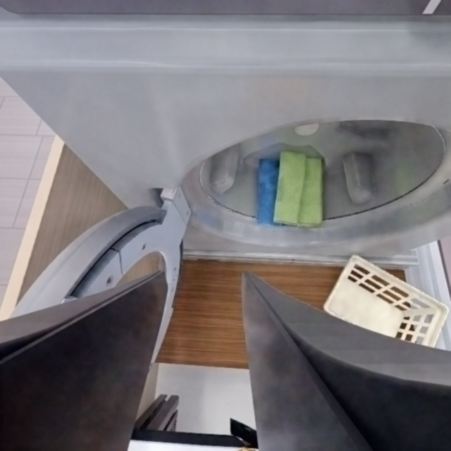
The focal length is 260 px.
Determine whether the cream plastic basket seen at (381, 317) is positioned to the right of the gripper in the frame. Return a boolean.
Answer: true
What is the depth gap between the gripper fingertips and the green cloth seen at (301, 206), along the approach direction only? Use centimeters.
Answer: About 22.6 centimeters along the axis.
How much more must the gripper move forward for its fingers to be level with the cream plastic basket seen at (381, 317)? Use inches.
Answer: About 6.3 inches.
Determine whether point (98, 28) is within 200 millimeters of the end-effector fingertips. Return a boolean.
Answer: true
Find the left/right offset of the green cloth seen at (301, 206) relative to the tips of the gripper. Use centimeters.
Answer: From here, 11.5 centimeters to the right.
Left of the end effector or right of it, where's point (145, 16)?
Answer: For point (145, 16), it's left.
